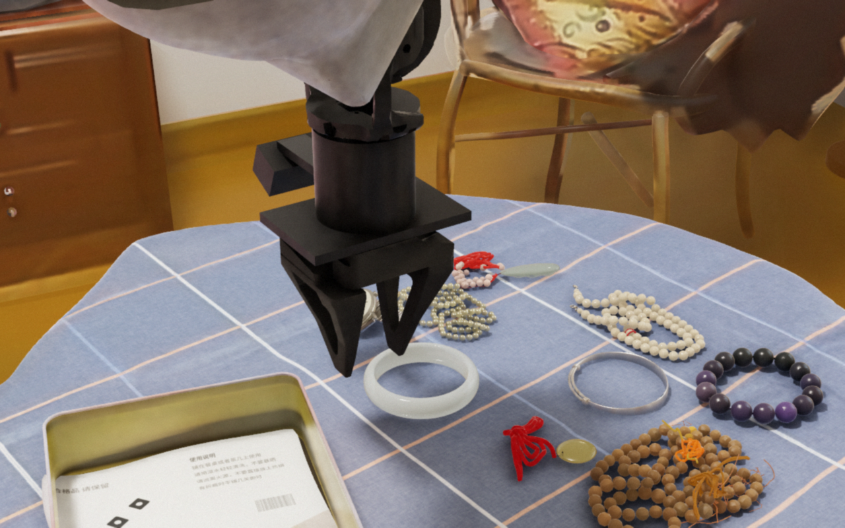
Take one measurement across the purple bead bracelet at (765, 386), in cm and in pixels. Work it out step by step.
True size ≈ 8.1 cm
Opposite edges: (697, 386), (821, 386)
Apparent size = 821 - 697 = 124 px
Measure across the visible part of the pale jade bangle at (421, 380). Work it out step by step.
True size ≈ 7.5 cm
Opposite edges: (363, 380), (479, 380)
Apparent size = 479 - 363 = 116 px
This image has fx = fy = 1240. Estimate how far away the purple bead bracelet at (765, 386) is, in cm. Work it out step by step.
Depth = focal length × true size / apparent size = 1240 × 8.1 / 124 = 81.0 cm
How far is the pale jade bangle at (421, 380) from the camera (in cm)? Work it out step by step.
Depth = focal length × true size / apparent size = 1240 × 7.5 / 116 = 80.2 cm
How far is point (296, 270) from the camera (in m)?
0.707
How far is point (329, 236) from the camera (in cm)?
67.9
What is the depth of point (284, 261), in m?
0.717
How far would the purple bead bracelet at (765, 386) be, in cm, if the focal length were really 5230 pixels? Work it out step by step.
Depth = focal length × true size / apparent size = 5230 × 8.1 / 124 = 341.6 cm
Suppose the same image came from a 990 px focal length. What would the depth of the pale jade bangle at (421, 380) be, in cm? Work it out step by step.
Depth = focal length × true size / apparent size = 990 × 7.5 / 116 = 64.0 cm
